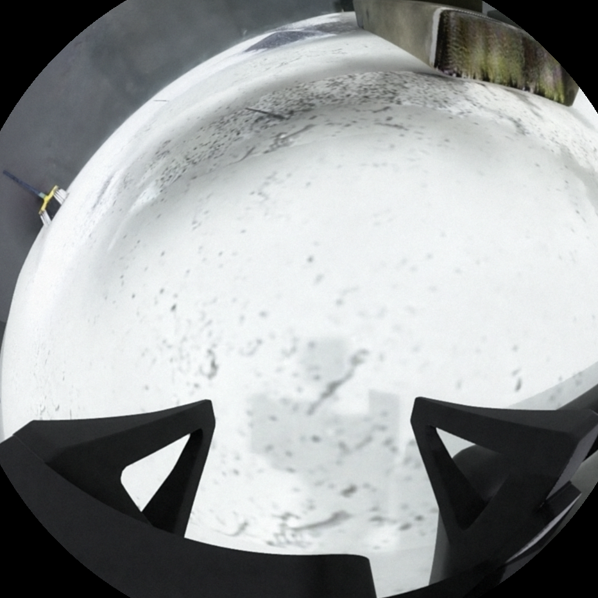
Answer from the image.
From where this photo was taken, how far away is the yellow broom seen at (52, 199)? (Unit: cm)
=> about 82.2 cm
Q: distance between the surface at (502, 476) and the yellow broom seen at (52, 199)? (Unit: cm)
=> about 195.0 cm
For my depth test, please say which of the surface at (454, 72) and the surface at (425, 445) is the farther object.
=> the surface at (454, 72)
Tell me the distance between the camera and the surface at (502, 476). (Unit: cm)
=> about 6.4 cm
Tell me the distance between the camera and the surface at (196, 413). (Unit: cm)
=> about 7.6 cm
